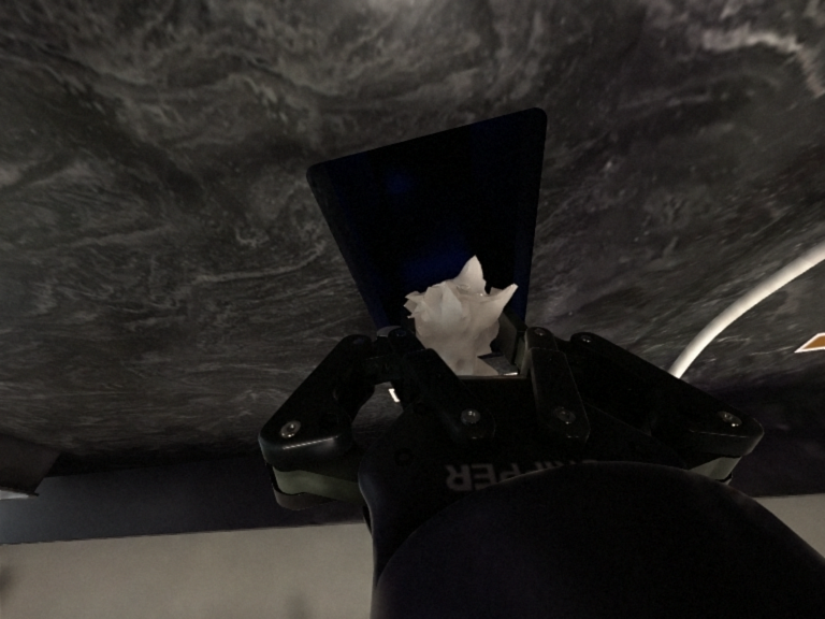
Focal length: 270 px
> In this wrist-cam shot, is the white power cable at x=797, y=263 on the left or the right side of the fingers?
It's right for the white power cable at x=797, y=263.
